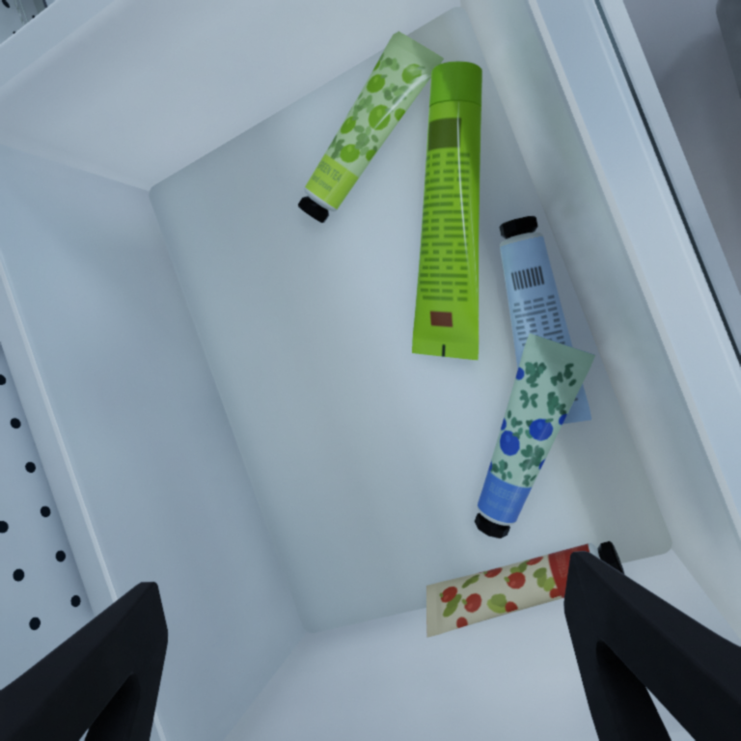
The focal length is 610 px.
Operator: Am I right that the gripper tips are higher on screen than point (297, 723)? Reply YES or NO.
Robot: YES.
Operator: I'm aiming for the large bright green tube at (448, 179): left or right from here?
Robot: Looks like right.
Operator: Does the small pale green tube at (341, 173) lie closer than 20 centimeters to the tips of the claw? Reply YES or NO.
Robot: NO.
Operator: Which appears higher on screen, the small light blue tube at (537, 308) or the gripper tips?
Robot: The small light blue tube at (537, 308) is higher in the image.
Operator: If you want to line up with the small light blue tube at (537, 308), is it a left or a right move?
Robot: Should be right.
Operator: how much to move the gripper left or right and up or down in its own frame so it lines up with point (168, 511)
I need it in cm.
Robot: The alignment correction needed for point (168, 511) in gripper coordinates is 11.3 centimeters to the left and 14.4 centimeters down.
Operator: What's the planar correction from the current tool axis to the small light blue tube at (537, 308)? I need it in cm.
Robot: To line the gripper up with the small light blue tube at (537, 308) in its own frame, it should move 9.8 centimeters to the right and 2.3 centimeters down.
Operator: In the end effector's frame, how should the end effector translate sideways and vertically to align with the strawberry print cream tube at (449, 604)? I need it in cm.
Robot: It's 5.3 centimeters to the right and 19.3 centimeters down in the gripper's frame.
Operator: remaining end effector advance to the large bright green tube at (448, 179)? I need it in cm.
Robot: 26.3 centimeters more.
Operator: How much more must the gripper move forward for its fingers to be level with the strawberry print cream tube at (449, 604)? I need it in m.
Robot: 0.186 meters.
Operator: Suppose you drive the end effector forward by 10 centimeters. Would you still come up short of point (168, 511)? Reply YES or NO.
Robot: YES.
